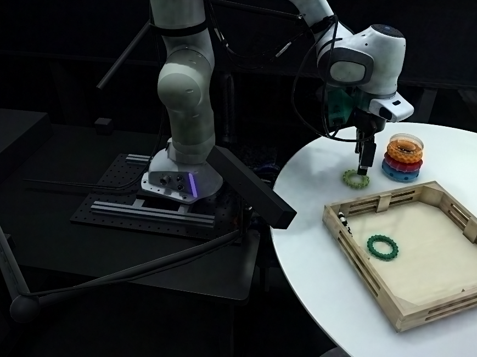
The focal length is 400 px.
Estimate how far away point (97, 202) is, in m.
1.067
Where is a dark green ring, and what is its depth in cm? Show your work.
Location: (372, 240)
Edge pixels: (367, 241), (397, 252)
Size in pixels = sqrt((397 - 367)**2 + (252 - 241)**2) = 32 px
True size ~ 6.4 cm
Distance from the camera = focal length * true size / size in pixels = 400 * 6.4 / 32 = 80.0 cm
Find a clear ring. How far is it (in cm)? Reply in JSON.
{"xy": [394, 144], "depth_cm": 101.5}
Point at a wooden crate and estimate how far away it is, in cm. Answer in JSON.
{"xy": [431, 250], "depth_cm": 85.0}
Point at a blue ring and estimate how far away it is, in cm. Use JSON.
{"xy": [385, 168], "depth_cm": 105.8}
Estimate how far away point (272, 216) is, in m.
0.540
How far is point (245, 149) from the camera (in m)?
1.341
